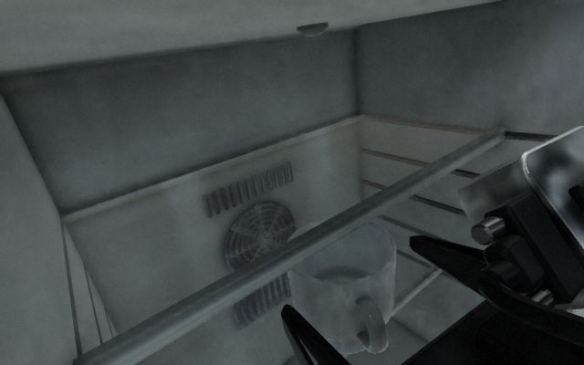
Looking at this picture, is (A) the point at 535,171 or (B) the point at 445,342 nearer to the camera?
(A) the point at 535,171

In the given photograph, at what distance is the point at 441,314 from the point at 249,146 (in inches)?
11.16

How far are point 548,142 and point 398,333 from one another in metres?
0.384

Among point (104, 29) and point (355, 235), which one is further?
point (355, 235)

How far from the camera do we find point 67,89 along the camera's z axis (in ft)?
0.639

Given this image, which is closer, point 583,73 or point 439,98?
point 583,73

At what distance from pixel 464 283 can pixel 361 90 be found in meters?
0.216

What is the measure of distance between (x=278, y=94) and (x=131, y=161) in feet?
0.439

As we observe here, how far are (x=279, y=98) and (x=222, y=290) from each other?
20.7cm

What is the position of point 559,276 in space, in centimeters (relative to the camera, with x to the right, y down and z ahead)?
(5.7, 2.0, 6.9)

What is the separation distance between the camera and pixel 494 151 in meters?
0.257

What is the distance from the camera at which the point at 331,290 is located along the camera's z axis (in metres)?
0.185

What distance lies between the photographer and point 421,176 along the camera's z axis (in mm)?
182

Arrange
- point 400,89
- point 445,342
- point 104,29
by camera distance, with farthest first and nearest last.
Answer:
point 400,89, point 445,342, point 104,29

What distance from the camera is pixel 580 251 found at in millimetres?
75

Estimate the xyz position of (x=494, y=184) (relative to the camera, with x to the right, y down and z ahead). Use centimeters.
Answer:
(5.6, 0.1, 8.8)

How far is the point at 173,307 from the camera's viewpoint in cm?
11.0

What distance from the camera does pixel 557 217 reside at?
0.077 metres

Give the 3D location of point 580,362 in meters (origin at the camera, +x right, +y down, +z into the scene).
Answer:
(0.088, 0.055, 0.097)

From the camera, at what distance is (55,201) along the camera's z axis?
0.206 metres

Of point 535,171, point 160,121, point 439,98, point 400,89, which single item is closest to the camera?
point 535,171

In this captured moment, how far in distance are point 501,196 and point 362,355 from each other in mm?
363

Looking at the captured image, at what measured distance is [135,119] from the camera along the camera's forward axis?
0.727 ft
